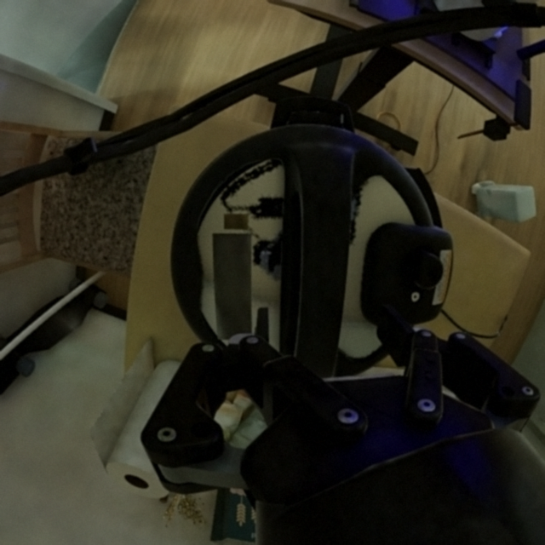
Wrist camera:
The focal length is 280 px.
1. Please tell me whether the spot at [310, 186] or the long white pole near [19, 338] is farther from the camera.
long white pole near [19, 338]
2. what depth is the pale box near [519, 207] at
I need it in cm. Number only.
86.3
3. Camera-to-spot at [31, 243] range (cm)? Number only.
69.7
4. Guess how far the spot at [194, 83] is from the lens. I need it in cm. Number only.
102.7
5. Please report the distance between the lens and the spot at [154, 405]. I need it in cm. Number only.
41.8
6. How much greater is the camera distance to the spot at [91, 507] than to the spot at [507, 83] (cm)? Number only.
8.3
7. How far does the spot at [507, 83] sit from the pale box near [519, 207] (cm)? Number only.
82.3
